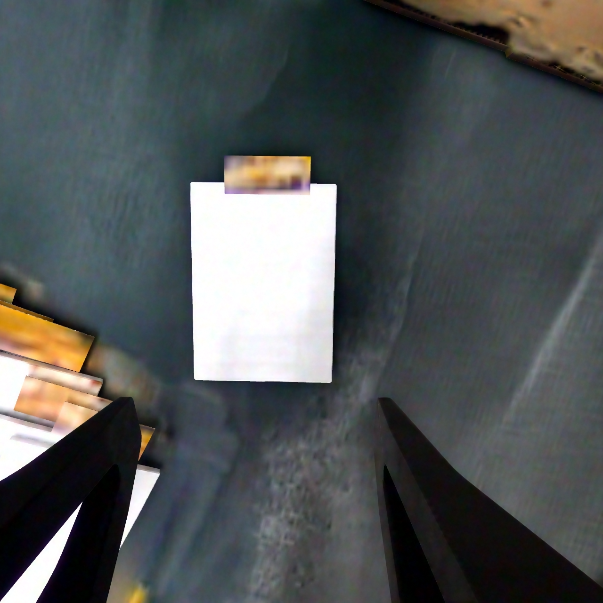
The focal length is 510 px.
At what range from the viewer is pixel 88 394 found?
0.151m

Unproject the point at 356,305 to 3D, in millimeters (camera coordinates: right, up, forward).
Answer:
(16, -1, 152)

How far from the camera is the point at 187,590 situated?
16.8cm

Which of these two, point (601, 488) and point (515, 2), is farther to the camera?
point (601, 488)

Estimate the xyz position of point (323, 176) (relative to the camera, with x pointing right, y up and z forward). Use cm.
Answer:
(0.6, 3.6, 14.6)

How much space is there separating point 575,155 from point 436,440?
0.303 feet

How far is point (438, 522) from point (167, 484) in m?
0.114

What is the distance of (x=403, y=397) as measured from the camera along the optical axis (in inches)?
6.15

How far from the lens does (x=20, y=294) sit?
0.153 metres

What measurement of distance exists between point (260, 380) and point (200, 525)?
0.054 metres

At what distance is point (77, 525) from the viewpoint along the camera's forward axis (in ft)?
0.335

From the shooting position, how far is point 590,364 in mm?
153

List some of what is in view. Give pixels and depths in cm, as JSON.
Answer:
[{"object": "white rectangular panel", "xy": [275, 323], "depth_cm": 15.0}]

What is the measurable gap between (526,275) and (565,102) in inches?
1.91

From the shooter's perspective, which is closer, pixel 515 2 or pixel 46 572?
pixel 515 2

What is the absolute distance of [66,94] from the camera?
0.471 ft

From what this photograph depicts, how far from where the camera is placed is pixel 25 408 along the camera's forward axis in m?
0.148

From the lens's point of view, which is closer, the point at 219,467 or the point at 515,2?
the point at 515,2
